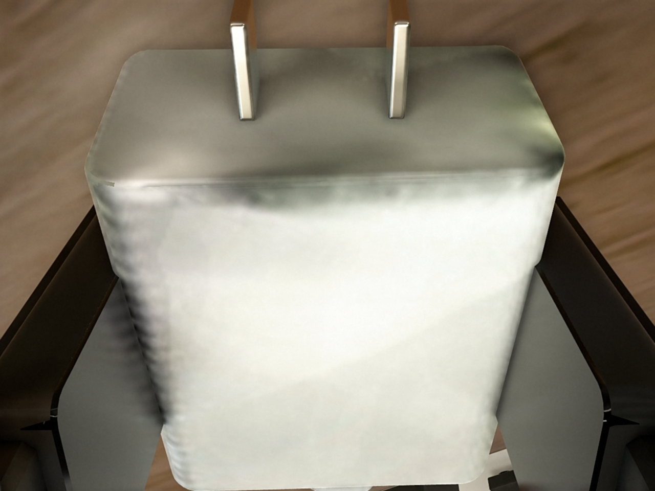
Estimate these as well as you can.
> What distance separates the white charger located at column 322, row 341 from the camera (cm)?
approximately 7.0cm
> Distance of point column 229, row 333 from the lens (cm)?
approximately 6.8cm
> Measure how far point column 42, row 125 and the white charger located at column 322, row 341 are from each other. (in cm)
approximately 5.8cm
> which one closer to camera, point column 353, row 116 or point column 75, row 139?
point column 353, row 116
